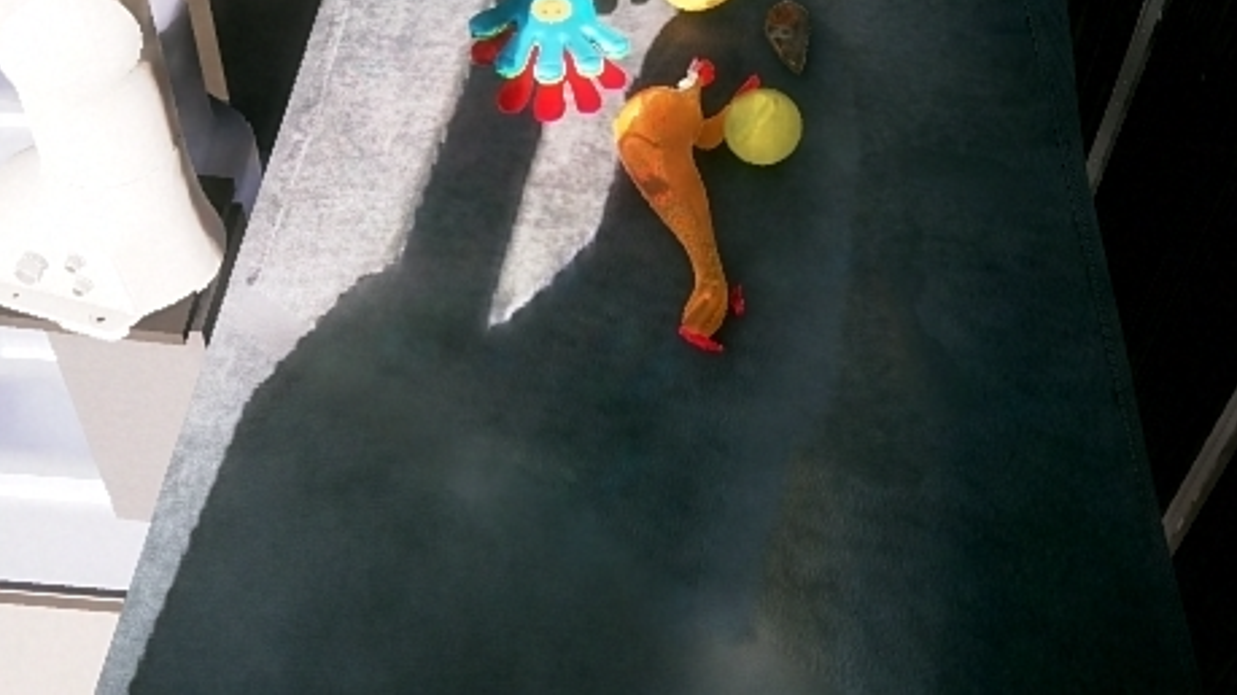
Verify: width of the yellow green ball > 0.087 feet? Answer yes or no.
Yes

